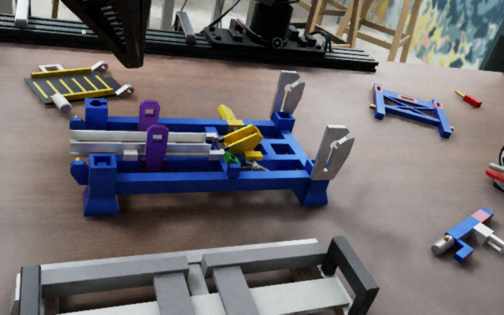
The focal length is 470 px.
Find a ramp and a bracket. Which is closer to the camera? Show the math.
Ramp: at (66, 85), depth ≈ 55.0 cm
Bracket: at (153, 157), depth ≈ 41.2 cm
Comparison: 41.2 < 55.0
Answer: bracket
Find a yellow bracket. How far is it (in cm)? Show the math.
Location: (227, 142)
Edges: (223, 150), (260, 133)
Apparent size = √((260 - 223)² + (150 - 133)²) = 41 px
Real size ≈ 4.1 cm
Distance = focal length · real size / apparent size = 470 · 4.1 / 41 = 47.0 cm
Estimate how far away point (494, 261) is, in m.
0.445
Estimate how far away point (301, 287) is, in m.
0.325
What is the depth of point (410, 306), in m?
0.373
